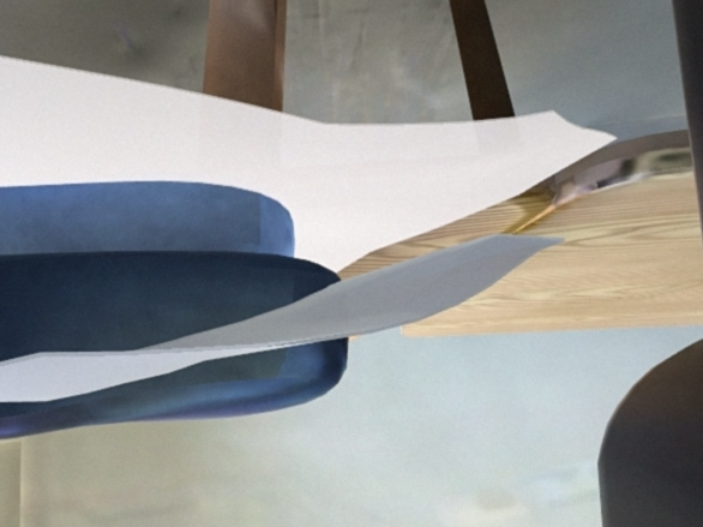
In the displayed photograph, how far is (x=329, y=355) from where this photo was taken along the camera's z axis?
0.148 meters

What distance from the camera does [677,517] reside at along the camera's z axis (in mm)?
112

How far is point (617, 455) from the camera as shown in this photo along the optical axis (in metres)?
0.140

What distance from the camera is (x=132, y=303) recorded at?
117 millimetres

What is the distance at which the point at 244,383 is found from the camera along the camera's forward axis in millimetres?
130

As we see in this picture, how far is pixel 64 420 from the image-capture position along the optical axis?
10.8cm

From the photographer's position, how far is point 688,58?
0.583 feet

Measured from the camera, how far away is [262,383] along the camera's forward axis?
13.4cm

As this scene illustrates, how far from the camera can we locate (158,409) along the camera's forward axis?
123 mm
